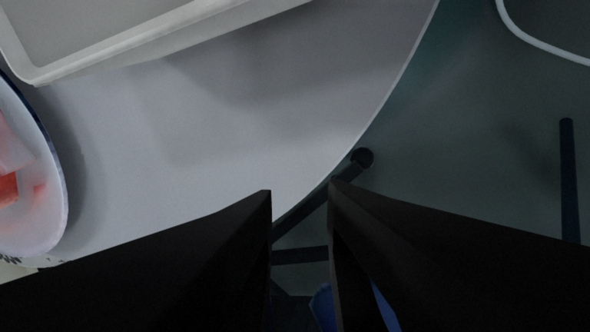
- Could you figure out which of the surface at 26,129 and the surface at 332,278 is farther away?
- The surface at 26,129, it's more distant.
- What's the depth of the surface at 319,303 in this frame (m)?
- It's about 0.553 metres away.
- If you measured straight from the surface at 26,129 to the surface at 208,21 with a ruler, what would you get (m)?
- ~0.189 metres
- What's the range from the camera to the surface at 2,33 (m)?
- Close to 0.117 metres.
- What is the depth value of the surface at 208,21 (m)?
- 0.105 metres or so.
